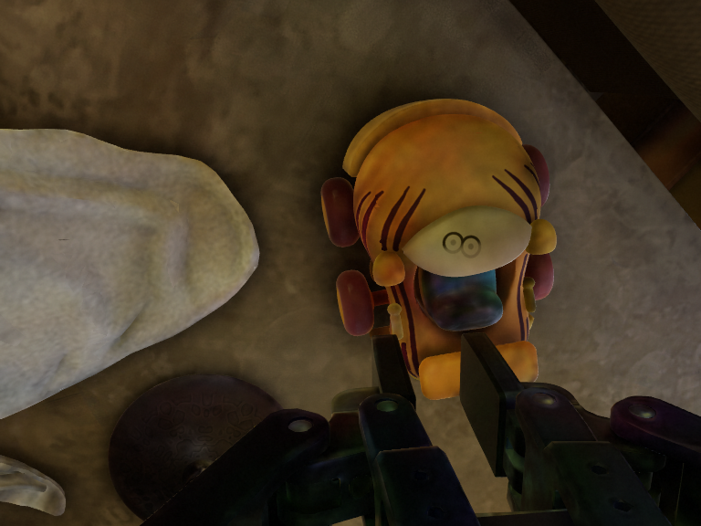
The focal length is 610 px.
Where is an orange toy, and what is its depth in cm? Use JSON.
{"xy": [455, 187], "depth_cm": 22.7}
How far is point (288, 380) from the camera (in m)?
0.304
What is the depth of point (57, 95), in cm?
25.0
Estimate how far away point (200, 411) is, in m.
0.289
